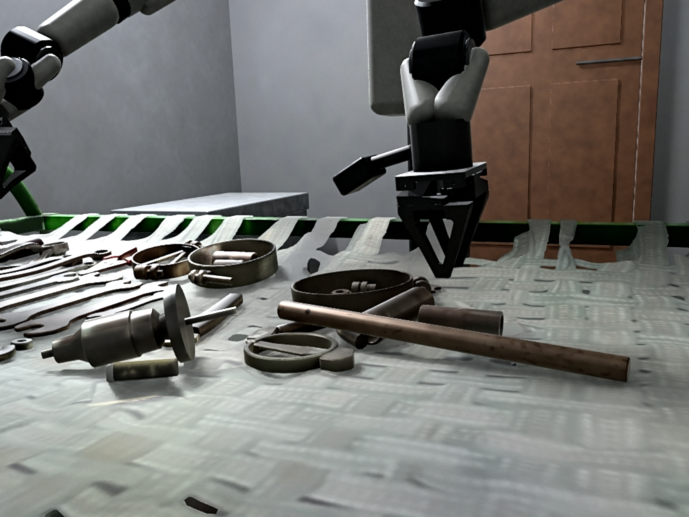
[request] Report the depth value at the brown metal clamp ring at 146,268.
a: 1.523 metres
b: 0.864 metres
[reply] b
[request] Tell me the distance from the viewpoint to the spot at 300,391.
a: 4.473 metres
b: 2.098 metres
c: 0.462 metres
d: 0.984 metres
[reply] c
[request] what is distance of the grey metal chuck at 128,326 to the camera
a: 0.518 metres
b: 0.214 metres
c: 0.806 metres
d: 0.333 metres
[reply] a
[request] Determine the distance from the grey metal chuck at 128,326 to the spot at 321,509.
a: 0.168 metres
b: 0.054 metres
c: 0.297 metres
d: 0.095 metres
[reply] c
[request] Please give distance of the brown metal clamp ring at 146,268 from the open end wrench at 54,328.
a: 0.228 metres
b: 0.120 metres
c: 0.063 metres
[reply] a
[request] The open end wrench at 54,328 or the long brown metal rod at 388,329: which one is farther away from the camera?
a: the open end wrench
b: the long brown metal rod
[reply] a
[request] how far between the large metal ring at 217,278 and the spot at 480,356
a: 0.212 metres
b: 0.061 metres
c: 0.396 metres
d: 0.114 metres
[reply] c
